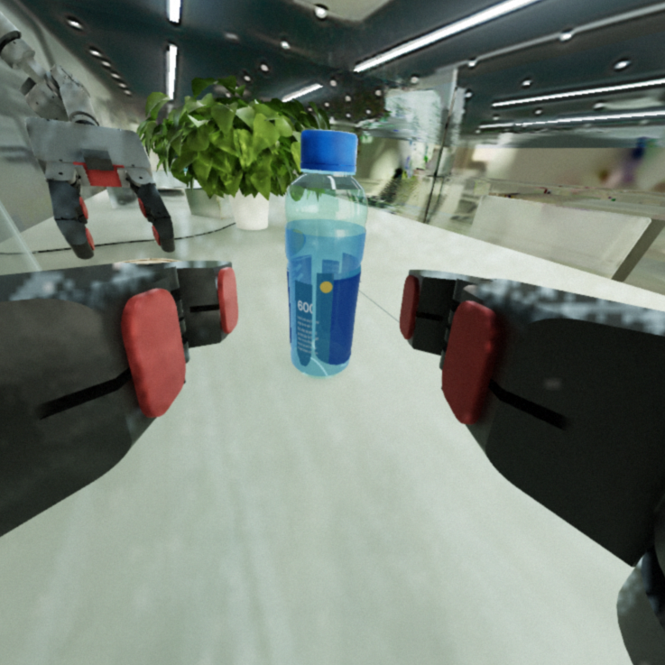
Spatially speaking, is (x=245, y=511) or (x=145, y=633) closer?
(x=145, y=633)

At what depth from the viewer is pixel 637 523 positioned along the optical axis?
0.144ft

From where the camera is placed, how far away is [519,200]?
1.165 meters

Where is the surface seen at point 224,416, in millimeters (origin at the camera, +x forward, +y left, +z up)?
(225, 96, -74)

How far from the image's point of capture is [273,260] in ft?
1.900

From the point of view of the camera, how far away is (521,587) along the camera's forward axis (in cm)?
14.2

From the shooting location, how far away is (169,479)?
0.585 ft

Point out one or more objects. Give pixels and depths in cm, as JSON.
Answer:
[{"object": "green potted plant", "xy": [231, 148], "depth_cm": 55.5}, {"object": "blue drink bottle", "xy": [327, 309], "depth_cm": 22.0}]

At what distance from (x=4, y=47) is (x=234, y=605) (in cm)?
100.8

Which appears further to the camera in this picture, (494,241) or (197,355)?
(494,241)

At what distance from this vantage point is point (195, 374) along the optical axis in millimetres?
265

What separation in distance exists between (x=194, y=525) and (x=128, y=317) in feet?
0.531

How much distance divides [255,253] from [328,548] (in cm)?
59.1

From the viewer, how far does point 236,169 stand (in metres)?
0.619

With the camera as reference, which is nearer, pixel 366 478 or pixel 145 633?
pixel 145 633

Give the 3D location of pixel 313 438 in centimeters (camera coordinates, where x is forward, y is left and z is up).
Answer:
(21.1, 1.6, -8.9)

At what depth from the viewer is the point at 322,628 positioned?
125 mm
